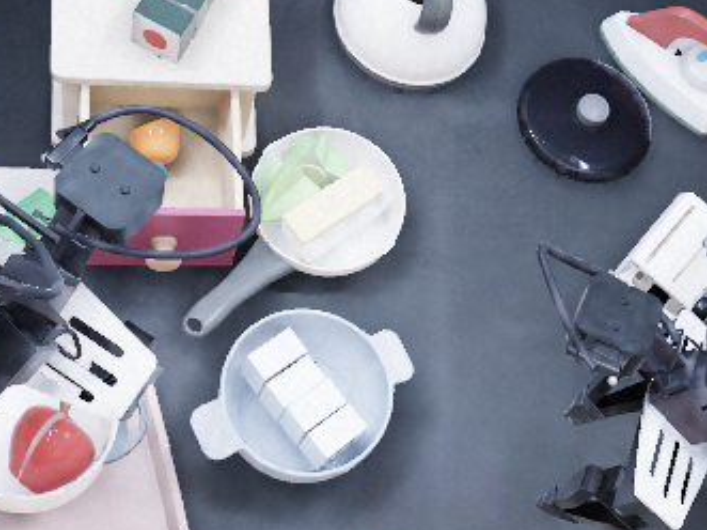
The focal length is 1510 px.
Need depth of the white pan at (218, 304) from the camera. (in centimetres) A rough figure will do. Approx. 106 cm
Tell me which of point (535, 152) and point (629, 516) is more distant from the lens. Point (535, 152)
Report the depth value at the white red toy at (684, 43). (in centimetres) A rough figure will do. Approx. 124 cm
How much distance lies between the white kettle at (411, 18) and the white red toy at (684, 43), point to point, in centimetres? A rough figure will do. Approx. 25 cm
